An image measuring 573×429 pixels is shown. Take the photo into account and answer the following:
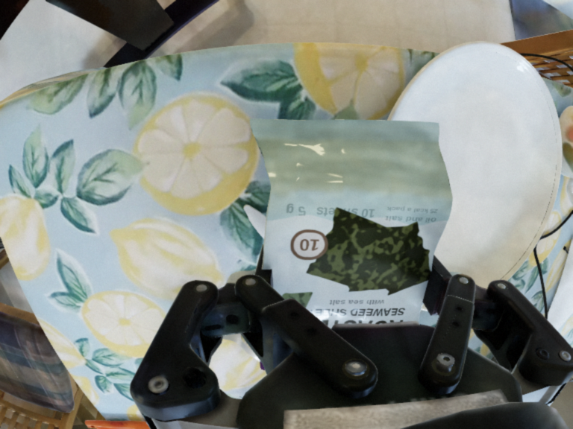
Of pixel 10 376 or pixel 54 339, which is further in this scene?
pixel 10 376

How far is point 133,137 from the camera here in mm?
160

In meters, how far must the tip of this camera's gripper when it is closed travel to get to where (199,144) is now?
0.106

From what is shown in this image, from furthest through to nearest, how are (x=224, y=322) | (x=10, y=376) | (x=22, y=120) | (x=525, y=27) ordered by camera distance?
1. (x=525, y=27)
2. (x=10, y=376)
3. (x=22, y=120)
4. (x=224, y=322)

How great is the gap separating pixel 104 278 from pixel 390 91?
0.243 metres

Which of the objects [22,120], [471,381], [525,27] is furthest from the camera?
[525,27]

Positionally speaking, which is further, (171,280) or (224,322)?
(171,280)

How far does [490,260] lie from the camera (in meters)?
0.232

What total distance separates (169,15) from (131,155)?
70.6 cm

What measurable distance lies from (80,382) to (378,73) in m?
0.389

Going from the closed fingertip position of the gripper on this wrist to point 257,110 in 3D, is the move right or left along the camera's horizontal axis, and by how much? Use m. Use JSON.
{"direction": "left", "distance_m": 0.050}

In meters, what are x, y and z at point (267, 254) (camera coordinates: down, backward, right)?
(0.017, -0.125, -0.008)

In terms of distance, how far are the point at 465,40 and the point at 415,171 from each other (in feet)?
3.964

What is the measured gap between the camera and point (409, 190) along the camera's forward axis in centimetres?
11.5

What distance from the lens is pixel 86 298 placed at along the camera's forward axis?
192 millimetres

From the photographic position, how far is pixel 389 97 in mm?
178

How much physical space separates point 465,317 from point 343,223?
0.061 meters

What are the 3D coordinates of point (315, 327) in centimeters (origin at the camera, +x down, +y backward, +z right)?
(3.3, -8.1, 0.9)

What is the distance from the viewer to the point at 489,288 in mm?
105

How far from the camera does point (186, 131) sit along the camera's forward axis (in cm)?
16.5

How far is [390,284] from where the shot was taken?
0.133m

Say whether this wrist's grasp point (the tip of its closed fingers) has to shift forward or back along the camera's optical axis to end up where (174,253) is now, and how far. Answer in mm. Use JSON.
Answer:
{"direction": "forward", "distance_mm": 26}

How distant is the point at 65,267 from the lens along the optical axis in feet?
0.591

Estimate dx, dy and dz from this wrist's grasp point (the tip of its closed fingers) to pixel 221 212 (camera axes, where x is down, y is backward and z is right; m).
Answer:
(-0.023, -0.022, -0.075)

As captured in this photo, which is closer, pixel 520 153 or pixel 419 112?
pixel 419 112

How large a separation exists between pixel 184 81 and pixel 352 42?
0.885 meters

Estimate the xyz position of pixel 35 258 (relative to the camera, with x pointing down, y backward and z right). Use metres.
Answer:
(0.035, -0.173, -0.197)
